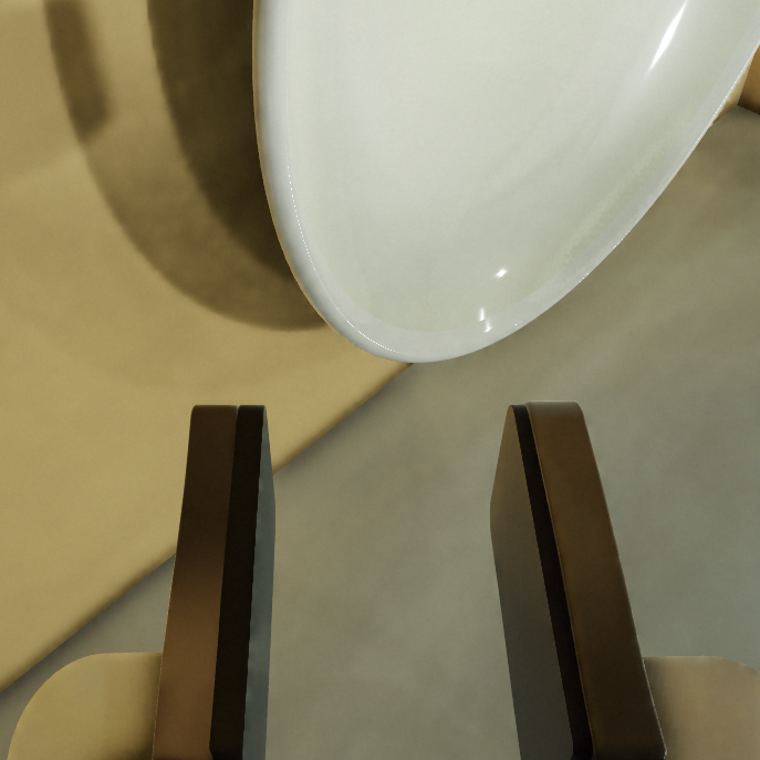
What distance is the surface at column 55, row 638 from the robot's fingertips? (in cm) 13.9
How far do I shift left or right to line up with the surface at column 133, row 120? (in cm) left 3.8
What's the along-axis gap between the gripper tips and the surface at column 133, row 120? (in cm) 6.9
